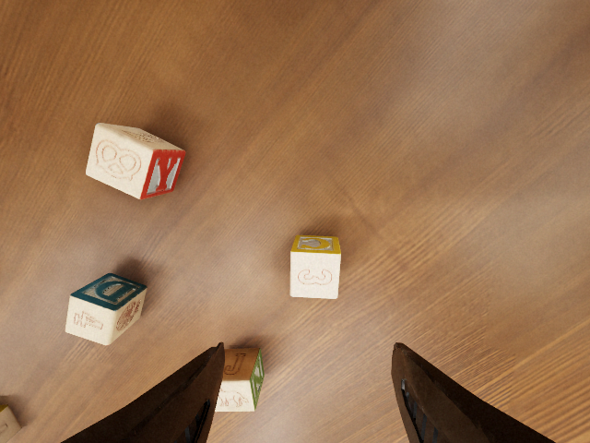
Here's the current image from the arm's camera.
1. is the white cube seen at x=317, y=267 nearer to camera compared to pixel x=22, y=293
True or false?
True
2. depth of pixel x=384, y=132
Roughly 5.5 inches.
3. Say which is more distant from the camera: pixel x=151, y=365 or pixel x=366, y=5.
Probably pixel x=151, y=365.
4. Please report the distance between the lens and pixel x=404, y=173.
It's roughly 5.7 inches from the lens.
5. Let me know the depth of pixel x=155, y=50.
I'd estimate 5.7 inches.
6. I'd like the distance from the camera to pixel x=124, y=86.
About 6.0 inches.
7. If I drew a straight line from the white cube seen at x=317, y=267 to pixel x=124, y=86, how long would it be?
Approximately 6.2 inches.
